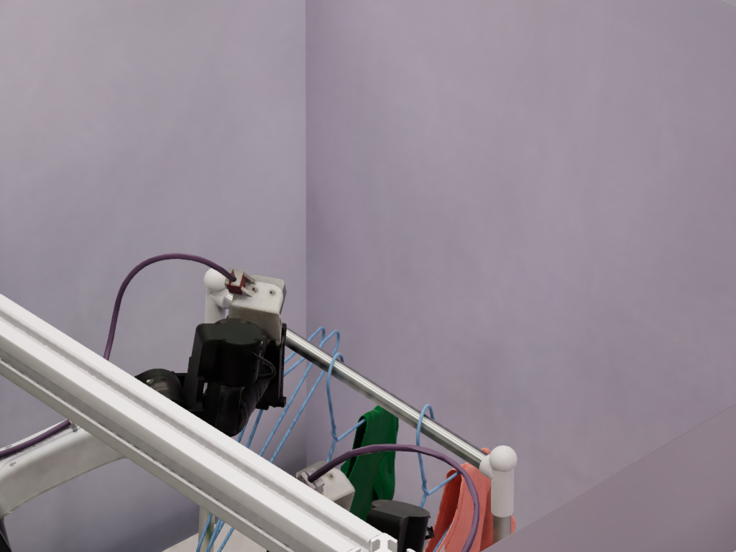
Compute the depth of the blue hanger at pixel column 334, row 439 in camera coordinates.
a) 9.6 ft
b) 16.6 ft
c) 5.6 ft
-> a
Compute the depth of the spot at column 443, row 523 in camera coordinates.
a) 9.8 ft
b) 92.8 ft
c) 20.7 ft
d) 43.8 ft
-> a
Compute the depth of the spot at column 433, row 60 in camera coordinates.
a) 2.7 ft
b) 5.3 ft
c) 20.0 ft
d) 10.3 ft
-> d
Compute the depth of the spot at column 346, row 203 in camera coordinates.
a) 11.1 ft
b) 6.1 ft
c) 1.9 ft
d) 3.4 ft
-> a
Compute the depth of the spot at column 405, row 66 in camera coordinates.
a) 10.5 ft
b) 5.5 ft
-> a
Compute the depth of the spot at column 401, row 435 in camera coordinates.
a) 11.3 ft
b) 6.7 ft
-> a
